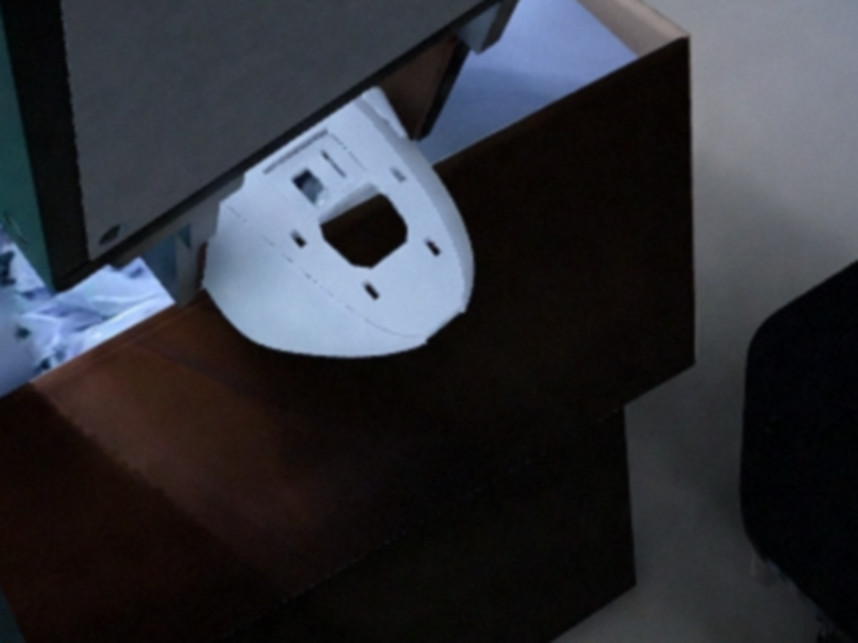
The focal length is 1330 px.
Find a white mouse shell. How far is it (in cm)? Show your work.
Position in the image: (302, 304)
Endpoints: (233, 325), (443, 185)
Apparent size = √((443 - 233)² + (325 - 185)²) = 252 px
Physical size ≈ 5.5 cm
Depth = focal length · physical size / apparent size = 1330 · 5.5 / 252 = 29.0 cm
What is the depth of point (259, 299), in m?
0.277
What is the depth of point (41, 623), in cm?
74.3
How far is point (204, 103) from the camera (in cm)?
16.6
